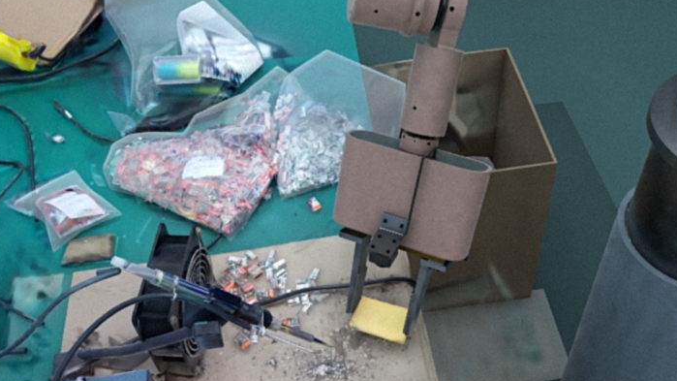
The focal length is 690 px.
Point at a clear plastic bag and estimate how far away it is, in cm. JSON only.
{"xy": [177, 32], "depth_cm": 109.5}
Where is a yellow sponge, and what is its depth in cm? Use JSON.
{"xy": [378, 319], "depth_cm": 75.3}
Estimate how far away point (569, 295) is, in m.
1.687
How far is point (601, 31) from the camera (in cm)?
242.9
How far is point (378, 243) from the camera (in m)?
0.680
